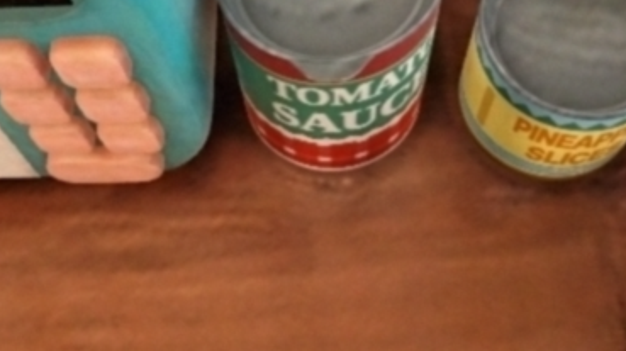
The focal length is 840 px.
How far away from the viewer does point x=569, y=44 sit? 0.262 meters
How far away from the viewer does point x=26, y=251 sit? 0.293 meters
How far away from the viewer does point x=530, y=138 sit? 0.268 meters
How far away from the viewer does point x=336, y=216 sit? 0.294 meters
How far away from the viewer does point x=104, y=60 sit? 0.204 meters
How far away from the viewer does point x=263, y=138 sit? 0.299 meters
